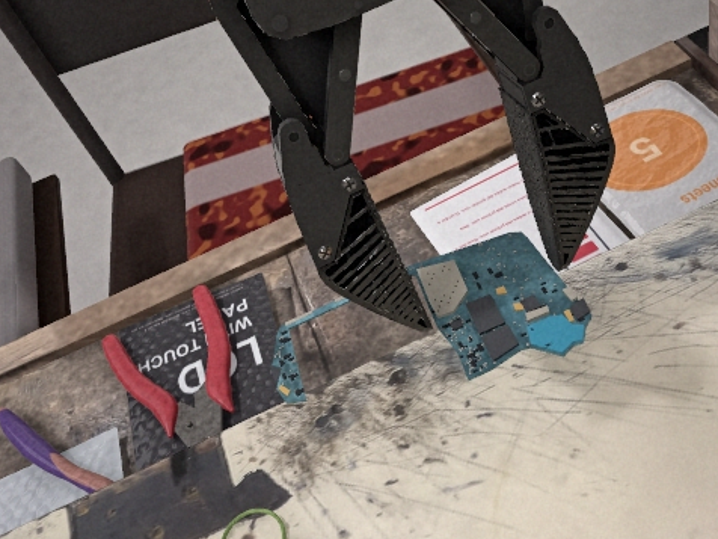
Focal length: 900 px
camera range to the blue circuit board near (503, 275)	33.3 centimeters.
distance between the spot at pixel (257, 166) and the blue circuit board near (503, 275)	72.7 centimeters.
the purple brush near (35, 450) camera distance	50.3 centimeters.
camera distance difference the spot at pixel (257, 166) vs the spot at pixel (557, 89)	74.8 centimeters.
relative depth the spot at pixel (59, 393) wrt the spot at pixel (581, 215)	24.0 centimeters.
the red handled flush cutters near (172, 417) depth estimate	49.9 centimeters.
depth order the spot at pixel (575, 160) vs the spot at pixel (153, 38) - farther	The spot at pixel (153, 38).
